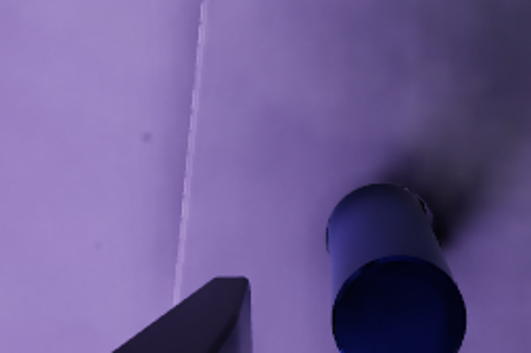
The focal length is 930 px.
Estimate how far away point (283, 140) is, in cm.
14.1
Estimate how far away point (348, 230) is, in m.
0.126
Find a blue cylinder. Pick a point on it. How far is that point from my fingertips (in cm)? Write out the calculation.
Where the fingertips would meet: pixel (393, 318), depth ≈ 11.0 cm
Blue cylinder: pixel (389, 318), depth ≈ 10.8 cm
Ahead = object depth − fingertip depth = 10.8 − 11.0 = -0.2 cm
Right of the fingertips ≈ -0.1 cm
Down from the fingertips ≈ 0.0 cm
Total distance = √(ahead² + right² + down²) = √((-0.2)² + (-0.1)² + 0.0²) = 0.2 cm
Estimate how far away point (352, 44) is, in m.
0.140
